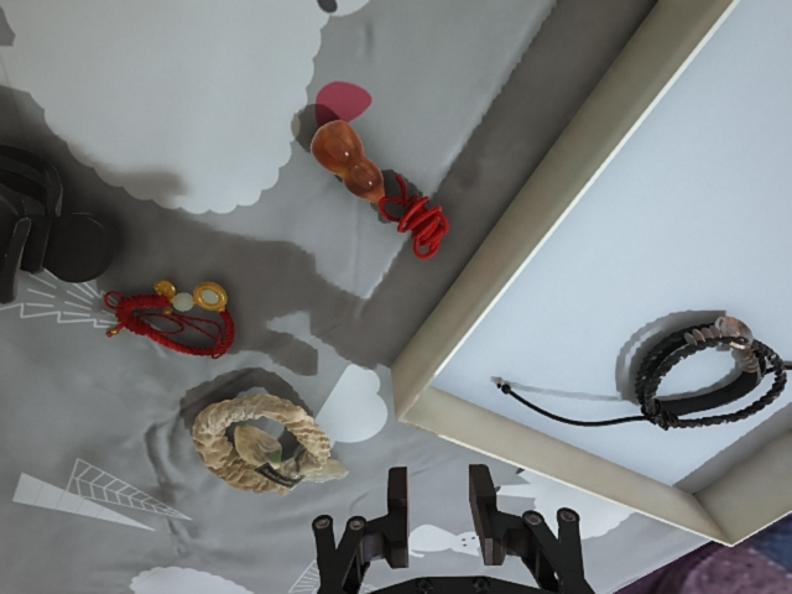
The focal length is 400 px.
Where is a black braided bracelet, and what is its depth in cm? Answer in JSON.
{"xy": [744, 342], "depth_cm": 18.4}
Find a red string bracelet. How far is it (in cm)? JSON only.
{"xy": [209, 301], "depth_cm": 17.7}
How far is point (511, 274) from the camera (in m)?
0.143
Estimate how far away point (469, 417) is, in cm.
20.5
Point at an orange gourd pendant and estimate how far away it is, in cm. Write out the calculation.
Position in the image: (417, 217)
Edge pixels: (384, 196), (439, 239)
Span in pixels = √((439 − 384)² + (239 − 196)²) = 70 px
Real span ≈ 2.8 cm
Distance = focal length × real span / span in pixels = 400 × 2.8 / 70 = 16.0 cm
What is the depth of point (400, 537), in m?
0.136
